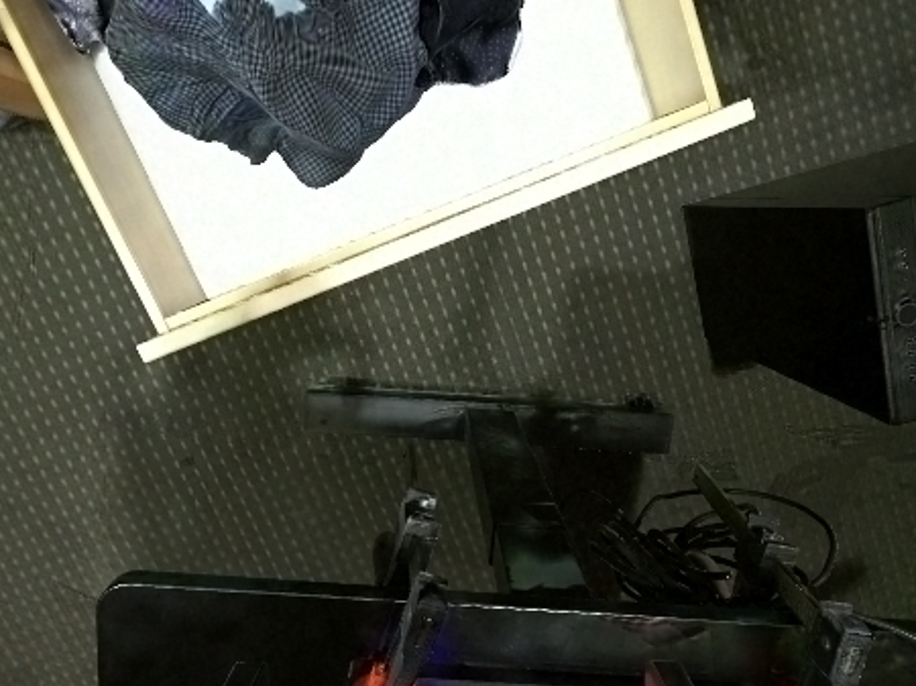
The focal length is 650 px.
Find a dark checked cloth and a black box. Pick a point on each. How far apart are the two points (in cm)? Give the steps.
Dark checked cloth: pixel (340, 35), depth ~ 63.2 cm
Black box: pixel (868, 326), depth ~ 68.5 cm
Difference in the image plane ~ 61.3 cm
Depth difference = 68.5 - 63.2 = 5.3 cm
Distance = sqrt(difference in the image plane**2 + depth difference**2) = sqrt(61.3**2 + 5.3**2) = 61.5 cm
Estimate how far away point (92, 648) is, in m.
1.235
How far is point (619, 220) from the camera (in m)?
1.089
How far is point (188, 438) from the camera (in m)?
1.149
